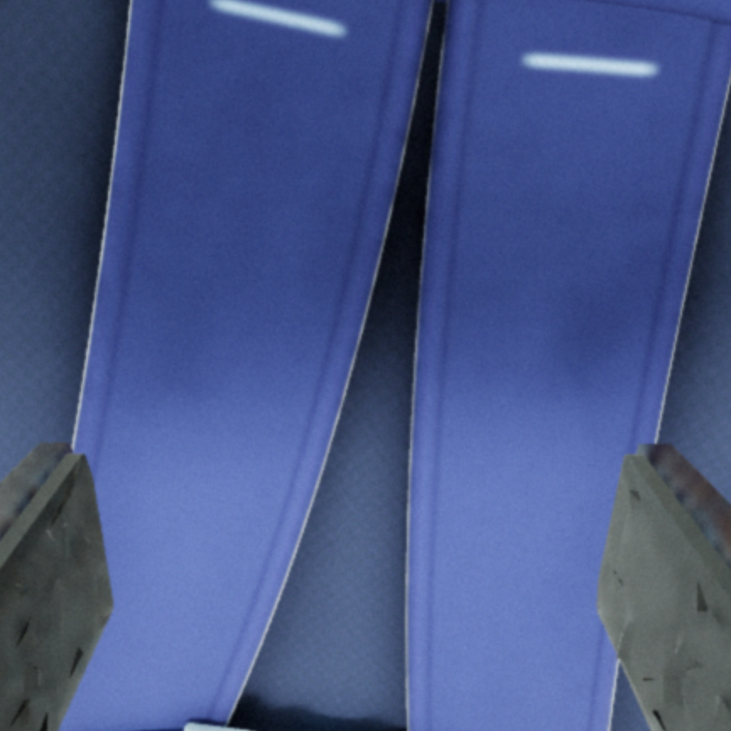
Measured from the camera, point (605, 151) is 13.1 cm away.
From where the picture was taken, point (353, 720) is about 18.1 cm away.
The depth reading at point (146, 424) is 14.0 cm.
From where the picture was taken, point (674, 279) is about 13.7 cm away.
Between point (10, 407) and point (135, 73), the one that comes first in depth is point (135, 73).
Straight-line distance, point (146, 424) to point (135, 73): 6.1 cm.
